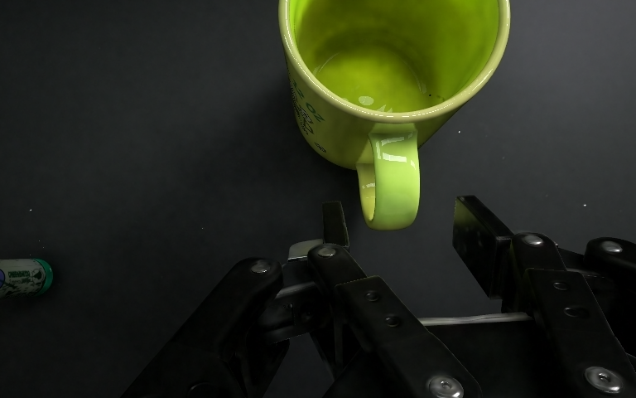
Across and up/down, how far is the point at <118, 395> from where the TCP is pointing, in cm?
left: 13.5 / down: 11.2
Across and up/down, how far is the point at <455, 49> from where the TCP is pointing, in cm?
right: 3.7 / up: 6.1
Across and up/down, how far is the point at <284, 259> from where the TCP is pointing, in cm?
left: 4.7 / down: 4.9
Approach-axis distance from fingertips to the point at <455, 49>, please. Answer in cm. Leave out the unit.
6.0
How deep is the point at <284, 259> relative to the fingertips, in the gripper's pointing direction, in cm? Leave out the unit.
6.0
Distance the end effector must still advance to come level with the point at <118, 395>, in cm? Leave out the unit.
2.8
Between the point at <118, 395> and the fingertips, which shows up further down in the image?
the point at <118, 395>
